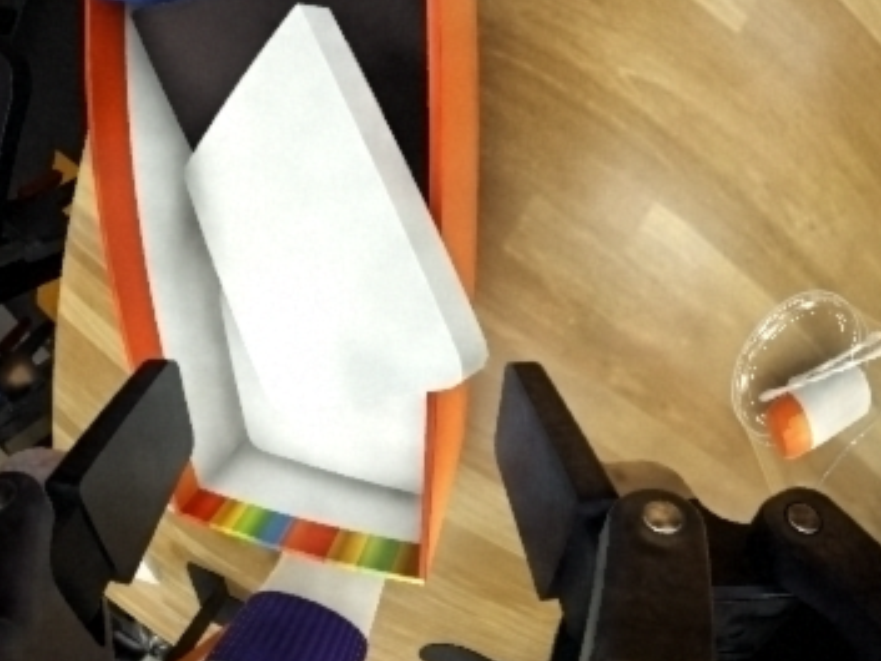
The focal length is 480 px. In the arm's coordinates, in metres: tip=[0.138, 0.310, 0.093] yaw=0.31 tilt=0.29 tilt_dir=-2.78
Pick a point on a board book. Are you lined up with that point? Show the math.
Board book: at (330, 205)
Going straight down, the gripper lands at: (373, 343)
Error right in the image ≈ -0.012 m
Error up in the image ≈ 0.030 m
Image right, in the arm's axes = (cos(yaw), sin(yaw)) = (cos(0.31), sin(0.31)) = (0.952, 0.305)
Image up, in the arm's axes = (-sin(yaw), cos(yaw)) = (-0.305, 0.952)
Move = error right × image right + error up × image up = -0.012 × (0.952, 0.305) + 0.030 × (-0.305, 0.952) = (-0.021, 0.025) m
Goal = tip + move = (0.138, 0.310) + (-0.021, 0.025) = (0.117, 0.335) m
Distance to move = √((-0.021)² + 0.025²) = 0.033 m
Lined up (within 0.02 m)? 0.033 ≥ 0.02, so no
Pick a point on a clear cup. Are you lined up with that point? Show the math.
Clear cup: at (872, 445)
Going straight down, the gripper lands at: (373, 343)
Error right in the image ≈ 0.220 m
Error up in the image ≈ -0.063 m
Image right, in the arm's axes = (cos(yaw), sin(yaw)) = (cos(0.31), sin(0.31)) = (0.952, 0.305)
Image up, in the arm's axes = (-sin(yaw), cos(yaw)) = (-0.305, 0.952)
Move = error right × image right + error up × image up = 0.220 × (0.952, 0.305) + (-0.063) × (-0.305, 0.952) = (0.229, 0.007) m
Goal = tip + move = (0.138, 0.310) + (0.229, 0.007) = (0.367, 0.317) m
Distance to move = √(0.229² + 0.007²) = 0.229 m
Lined up (within 0.02 m)? 0.229 ≥ 0.02, so no
